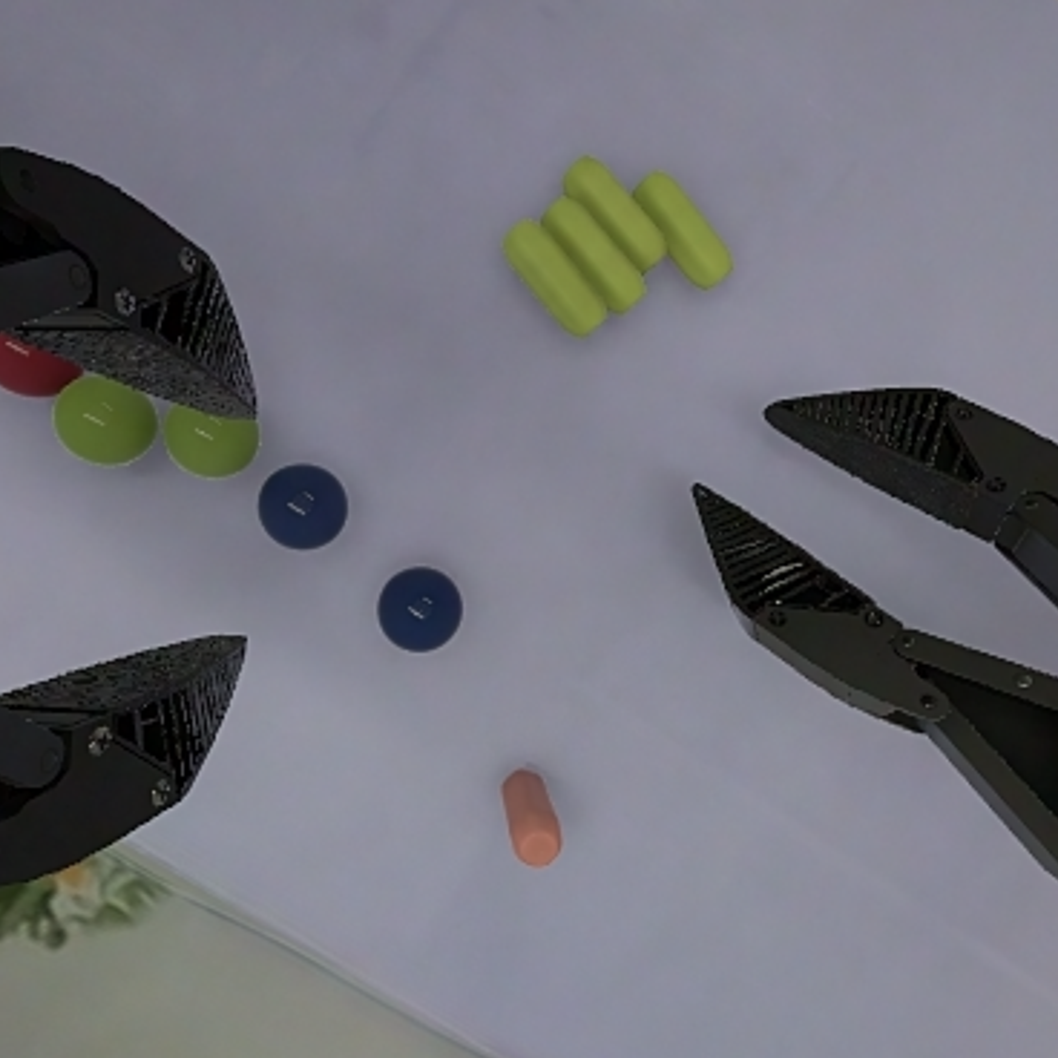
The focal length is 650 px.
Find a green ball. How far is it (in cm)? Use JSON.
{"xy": [110, 415], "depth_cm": 23.3}
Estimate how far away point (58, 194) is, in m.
0.101
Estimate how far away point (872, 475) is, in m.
0.214
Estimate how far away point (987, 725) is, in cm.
16.7
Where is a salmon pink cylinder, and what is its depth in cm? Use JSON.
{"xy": [518, 797], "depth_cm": 25.6}
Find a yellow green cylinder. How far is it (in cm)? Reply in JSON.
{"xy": [533, 254], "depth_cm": 25.9}
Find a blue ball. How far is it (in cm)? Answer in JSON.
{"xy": [291, 493], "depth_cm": 23.9}
